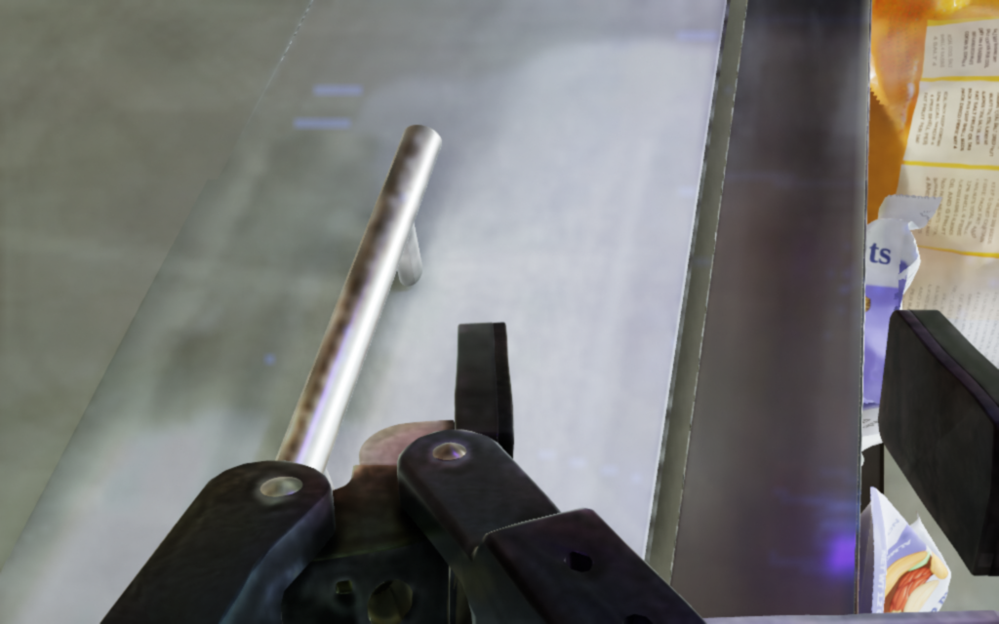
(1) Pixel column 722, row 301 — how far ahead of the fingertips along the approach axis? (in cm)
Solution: 10.5 centimetres
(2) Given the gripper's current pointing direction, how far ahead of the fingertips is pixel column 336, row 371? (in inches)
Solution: 2.7 inches
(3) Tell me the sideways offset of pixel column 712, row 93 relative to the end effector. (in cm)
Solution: Right 4.1 centimetres
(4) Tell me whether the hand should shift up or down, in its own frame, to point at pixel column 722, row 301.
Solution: Down
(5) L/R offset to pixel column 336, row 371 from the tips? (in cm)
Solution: Left 6.5 centimetres
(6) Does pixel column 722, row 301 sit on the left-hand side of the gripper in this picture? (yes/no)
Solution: No
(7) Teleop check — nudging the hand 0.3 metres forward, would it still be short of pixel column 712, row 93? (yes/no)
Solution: No
